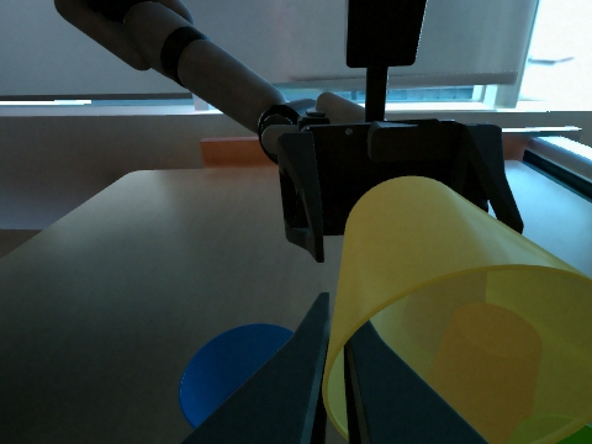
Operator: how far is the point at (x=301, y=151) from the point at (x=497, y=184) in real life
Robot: Approx. 9.5cm
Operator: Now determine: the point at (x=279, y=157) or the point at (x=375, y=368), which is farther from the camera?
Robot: The point at (x=279, y=157)
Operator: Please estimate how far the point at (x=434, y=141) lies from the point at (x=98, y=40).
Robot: Approx. 39.9cm
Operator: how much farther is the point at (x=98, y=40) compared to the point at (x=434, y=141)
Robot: Approx. 21.0cm
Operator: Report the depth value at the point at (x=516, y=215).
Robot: Approx. 13.2cm
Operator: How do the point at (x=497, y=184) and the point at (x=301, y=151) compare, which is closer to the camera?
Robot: The point at (x=497, y=184)
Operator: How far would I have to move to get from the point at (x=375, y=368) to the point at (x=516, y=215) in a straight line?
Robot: Approx. 10.6cm
